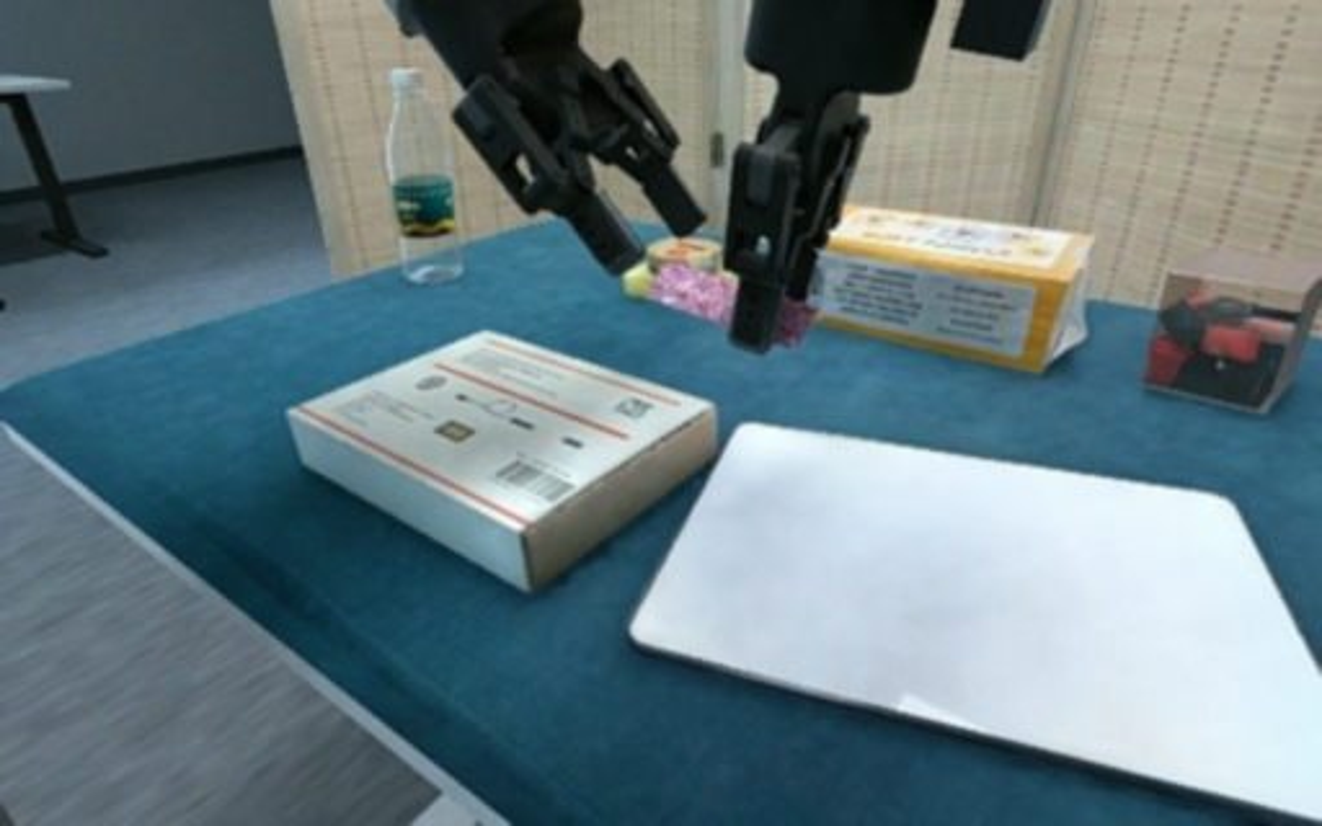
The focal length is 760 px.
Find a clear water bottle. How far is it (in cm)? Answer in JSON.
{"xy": [414, 163], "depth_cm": 75.2}
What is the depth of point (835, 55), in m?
0.297
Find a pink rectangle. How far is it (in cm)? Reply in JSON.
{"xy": [695, 282], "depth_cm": 39.8}
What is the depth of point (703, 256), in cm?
73.3
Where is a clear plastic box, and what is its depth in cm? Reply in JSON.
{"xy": [1225, 349], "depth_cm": 52.5}
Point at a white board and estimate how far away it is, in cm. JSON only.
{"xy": [1108, 615], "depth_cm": 35.3}
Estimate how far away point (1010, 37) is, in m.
0.262
